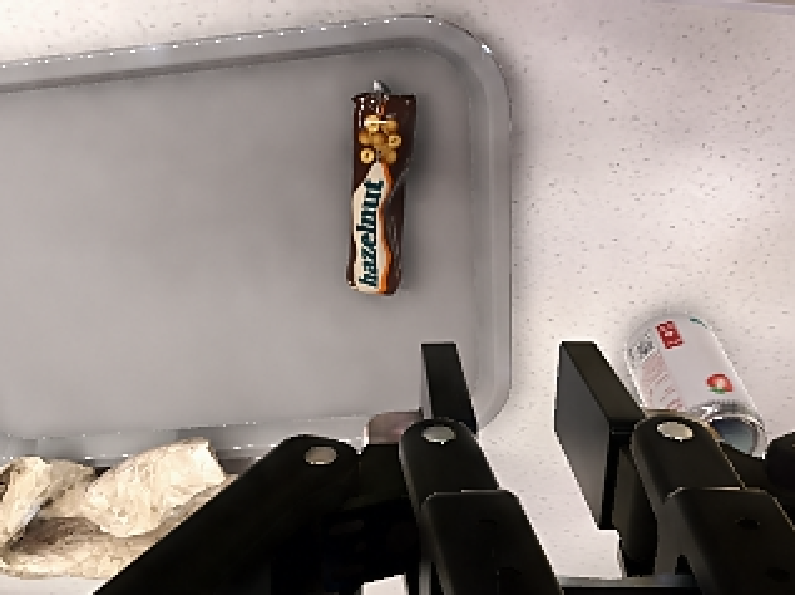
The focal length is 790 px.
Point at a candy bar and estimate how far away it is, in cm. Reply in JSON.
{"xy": [369, 234], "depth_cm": 45.9}
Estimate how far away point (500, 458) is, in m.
0.607
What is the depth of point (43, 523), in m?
0.631
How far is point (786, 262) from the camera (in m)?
0.498
